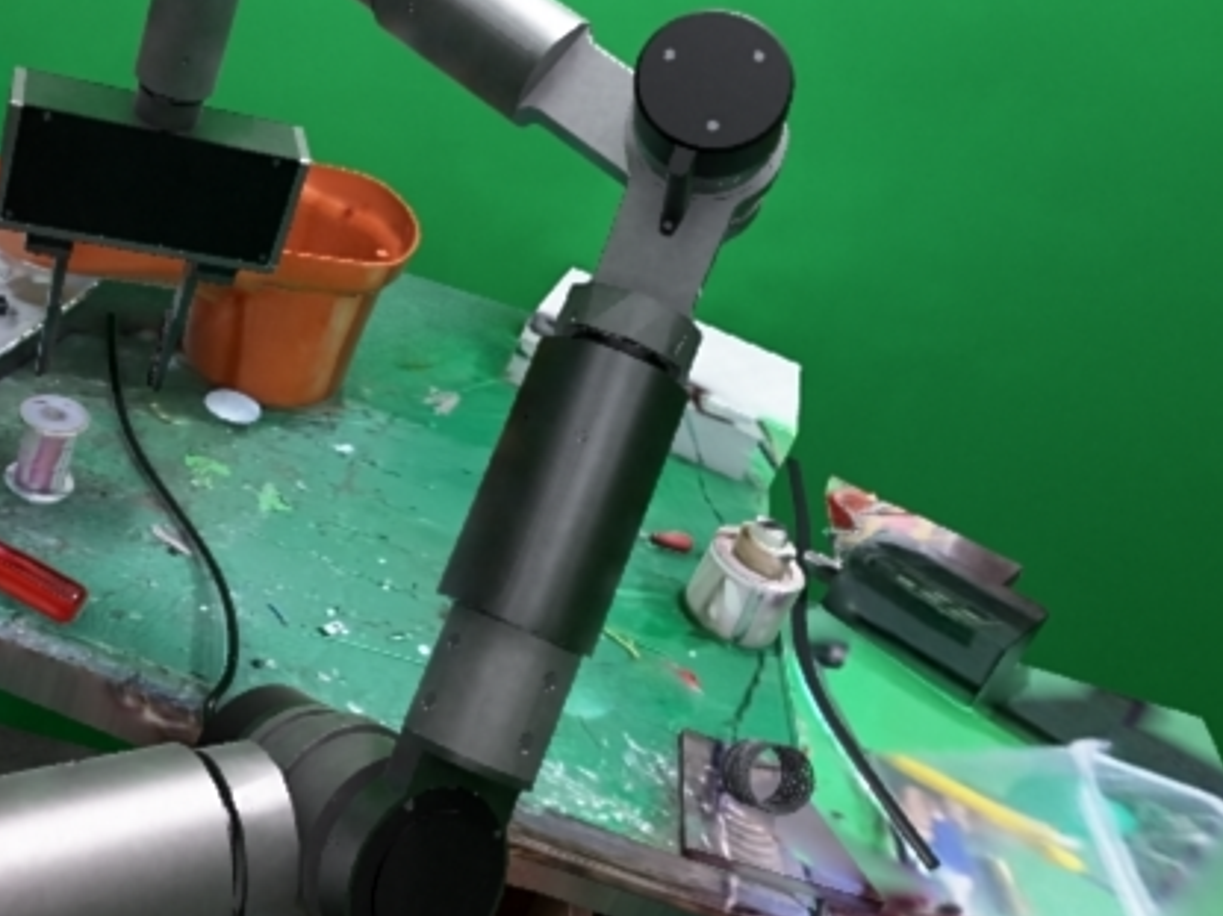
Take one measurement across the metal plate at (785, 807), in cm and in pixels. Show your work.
True span ~ 7.7 cm
Opposite edges: (764, 880), (802, 751)
Span in the image = sqrt((802 - 764)**2 + (880 - 751)**2) = 134 px
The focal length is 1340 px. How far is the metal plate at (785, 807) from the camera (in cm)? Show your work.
Depth = focal length * true span / span in the image = 1340 * 7.7 / 134 = 77.0 cm
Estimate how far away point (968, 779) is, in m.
0.90
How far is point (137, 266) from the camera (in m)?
0.90
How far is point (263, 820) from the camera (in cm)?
49.7
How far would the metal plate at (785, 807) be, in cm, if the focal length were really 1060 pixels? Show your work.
Depth = focal length * true span / span in the image = 1060 * 7.7 / 134 = 60.9 cm
